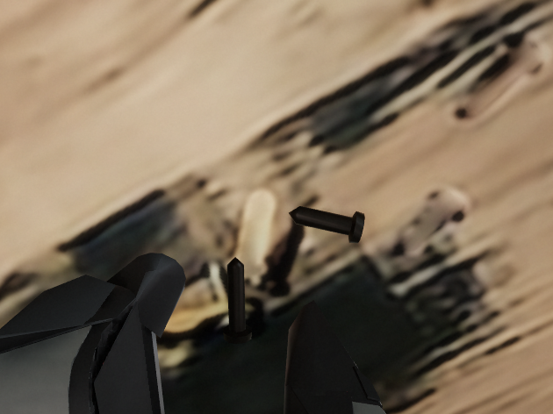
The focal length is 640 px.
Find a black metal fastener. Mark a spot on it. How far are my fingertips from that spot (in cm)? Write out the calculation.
Where the fingertips would meet: pixel (233, 338), depth ≈ 12.9 cm
Black metal fastener: pixel (236, 290), depth ≈ 13.4 cm
Ahead = object depth - fingertip depth = 13.4 - 12.9 = 0.5 cm
Right of the fingertips ≈ 0.1 cm
Down from the fingertips ≈ -0.9 cm
Total distance = √(ahead² + right² + down²) = √(0.5² + 0.1² + (-0.9)²) = 1.0 cm
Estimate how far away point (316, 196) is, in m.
0.13
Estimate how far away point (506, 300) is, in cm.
13.9
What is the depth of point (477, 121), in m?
0.12
